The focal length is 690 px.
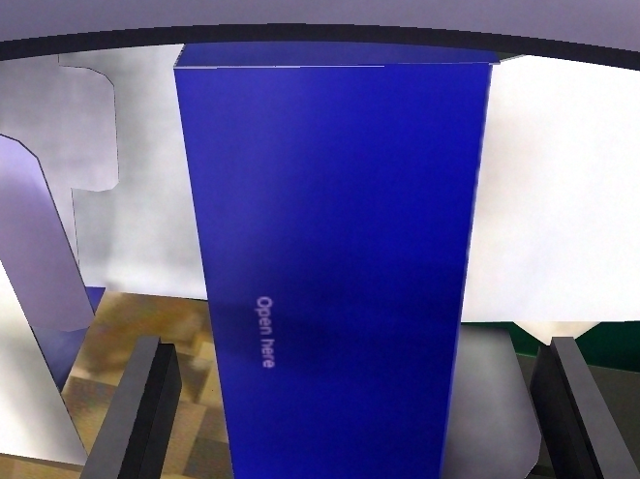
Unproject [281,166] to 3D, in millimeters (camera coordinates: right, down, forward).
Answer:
(-7, -14, 129)

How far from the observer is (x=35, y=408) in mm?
146

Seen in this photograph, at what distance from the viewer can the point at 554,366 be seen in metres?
0.127

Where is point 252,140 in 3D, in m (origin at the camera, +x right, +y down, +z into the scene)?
(-0.012, -0.018, 0.126)

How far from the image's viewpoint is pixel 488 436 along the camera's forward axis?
0.676 feet

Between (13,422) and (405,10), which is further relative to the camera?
(13,422)

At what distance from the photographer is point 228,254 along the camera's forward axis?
141 millimetres

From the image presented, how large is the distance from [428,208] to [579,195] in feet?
0.333

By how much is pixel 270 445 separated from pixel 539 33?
0.170m

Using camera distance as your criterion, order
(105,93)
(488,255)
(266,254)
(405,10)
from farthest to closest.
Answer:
(488,255), (105,93), (266,254), (405,10)

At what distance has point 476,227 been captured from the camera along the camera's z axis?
22.3 cm

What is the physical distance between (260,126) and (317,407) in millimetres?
75

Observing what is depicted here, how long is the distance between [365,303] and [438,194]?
3.0cm

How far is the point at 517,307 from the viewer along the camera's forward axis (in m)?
0.242

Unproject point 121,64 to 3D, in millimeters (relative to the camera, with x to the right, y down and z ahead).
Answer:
(-56, -49, 195)

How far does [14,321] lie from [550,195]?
158 millimetres

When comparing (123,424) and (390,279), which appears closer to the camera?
(123,424)

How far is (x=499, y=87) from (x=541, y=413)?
0.100 meters

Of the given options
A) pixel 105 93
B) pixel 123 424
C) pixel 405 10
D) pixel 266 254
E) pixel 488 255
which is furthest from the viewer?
pixel 488 255

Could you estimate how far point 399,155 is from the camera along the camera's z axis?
127mm

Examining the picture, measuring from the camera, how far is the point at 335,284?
0.476 feet

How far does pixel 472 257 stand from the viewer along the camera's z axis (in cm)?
23.0

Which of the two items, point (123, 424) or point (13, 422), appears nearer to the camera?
point (123, 424)
